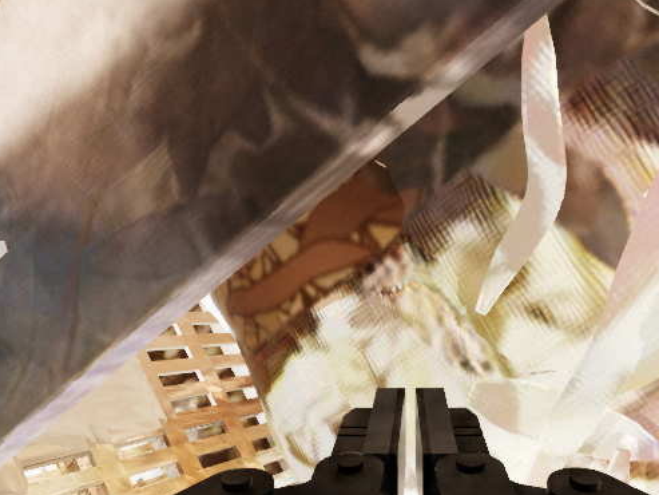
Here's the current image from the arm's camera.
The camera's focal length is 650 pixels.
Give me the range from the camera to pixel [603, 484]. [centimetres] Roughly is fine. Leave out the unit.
10
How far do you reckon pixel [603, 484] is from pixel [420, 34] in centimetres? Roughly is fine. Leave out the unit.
9
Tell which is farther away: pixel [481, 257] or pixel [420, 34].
pixel [481, 257]
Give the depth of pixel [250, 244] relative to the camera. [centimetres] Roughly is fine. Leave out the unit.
15
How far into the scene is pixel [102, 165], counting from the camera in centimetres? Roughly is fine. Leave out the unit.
17
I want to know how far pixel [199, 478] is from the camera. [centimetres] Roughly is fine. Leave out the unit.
30
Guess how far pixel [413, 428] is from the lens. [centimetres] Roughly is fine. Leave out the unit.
19
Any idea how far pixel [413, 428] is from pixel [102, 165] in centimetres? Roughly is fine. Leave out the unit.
11
